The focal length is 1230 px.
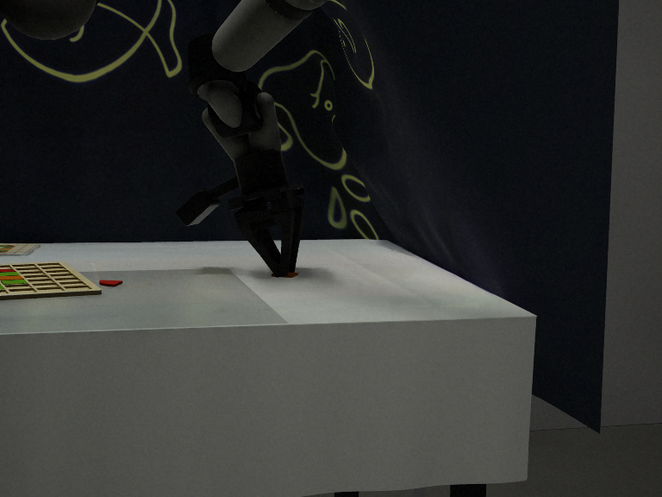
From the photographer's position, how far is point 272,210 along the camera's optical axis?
1.406m

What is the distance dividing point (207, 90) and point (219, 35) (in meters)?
0.067

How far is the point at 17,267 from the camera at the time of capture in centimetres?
146.8

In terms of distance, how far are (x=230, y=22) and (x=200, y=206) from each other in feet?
0.801

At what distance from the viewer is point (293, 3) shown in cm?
122.7

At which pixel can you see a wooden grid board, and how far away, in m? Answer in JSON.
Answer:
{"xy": [53, 279], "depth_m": 1.373}

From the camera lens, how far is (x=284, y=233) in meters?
1.414

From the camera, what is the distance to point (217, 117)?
1.390 meters

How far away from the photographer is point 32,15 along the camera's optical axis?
930 mm

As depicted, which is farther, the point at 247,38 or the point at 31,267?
the point at 31,267

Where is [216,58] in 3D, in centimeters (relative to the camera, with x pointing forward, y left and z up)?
(133.2, 12.4, 20.6)

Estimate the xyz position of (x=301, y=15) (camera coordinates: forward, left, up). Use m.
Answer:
(1.247, 0.030, 0.236)

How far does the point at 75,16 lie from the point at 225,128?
1.514 feet

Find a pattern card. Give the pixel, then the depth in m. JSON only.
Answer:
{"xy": [14, 247], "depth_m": 1.653}

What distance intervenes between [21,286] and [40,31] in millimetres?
457

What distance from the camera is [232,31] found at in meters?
1.297

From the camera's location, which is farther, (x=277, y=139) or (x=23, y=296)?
(x=277, y=139)

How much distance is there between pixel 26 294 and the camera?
1.274 m

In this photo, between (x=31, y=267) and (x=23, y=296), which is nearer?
(x=23, y=296)
